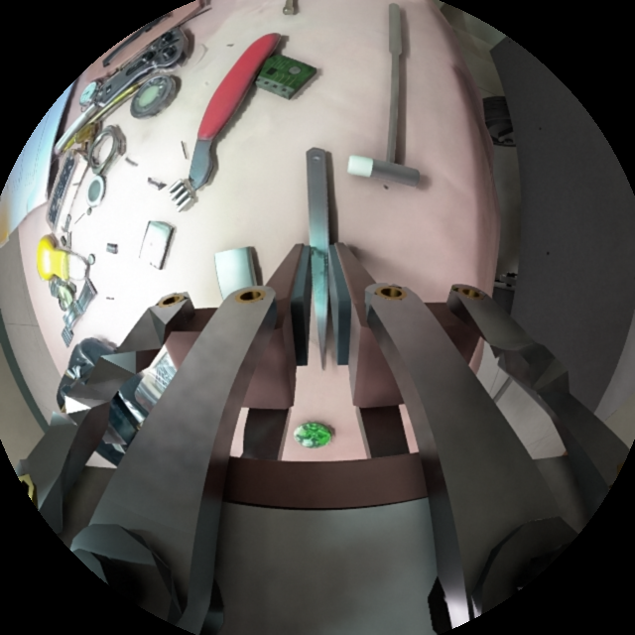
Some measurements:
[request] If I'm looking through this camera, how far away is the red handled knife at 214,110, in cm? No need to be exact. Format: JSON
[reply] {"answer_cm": 8}
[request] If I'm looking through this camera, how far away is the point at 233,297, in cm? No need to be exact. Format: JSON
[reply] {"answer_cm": 4}
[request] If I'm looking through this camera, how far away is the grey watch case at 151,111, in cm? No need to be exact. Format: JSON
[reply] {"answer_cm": 7}
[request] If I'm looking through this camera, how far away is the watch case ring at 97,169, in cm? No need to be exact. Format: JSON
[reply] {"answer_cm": 8}
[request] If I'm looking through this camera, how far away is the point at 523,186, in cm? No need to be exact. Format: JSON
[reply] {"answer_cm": 20}
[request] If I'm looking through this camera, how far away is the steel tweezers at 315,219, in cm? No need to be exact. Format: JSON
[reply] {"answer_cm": 10}
